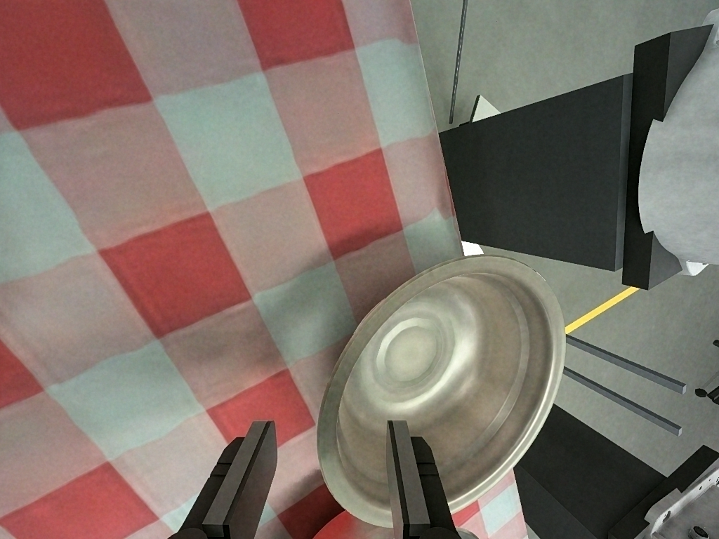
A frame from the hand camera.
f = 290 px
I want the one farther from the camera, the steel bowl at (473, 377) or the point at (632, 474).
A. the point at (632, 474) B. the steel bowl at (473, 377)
A
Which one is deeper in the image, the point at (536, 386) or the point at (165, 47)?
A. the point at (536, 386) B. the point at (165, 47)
A
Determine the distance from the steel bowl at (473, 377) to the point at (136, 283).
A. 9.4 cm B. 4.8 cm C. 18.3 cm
C
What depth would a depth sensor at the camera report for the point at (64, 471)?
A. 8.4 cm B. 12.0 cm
B
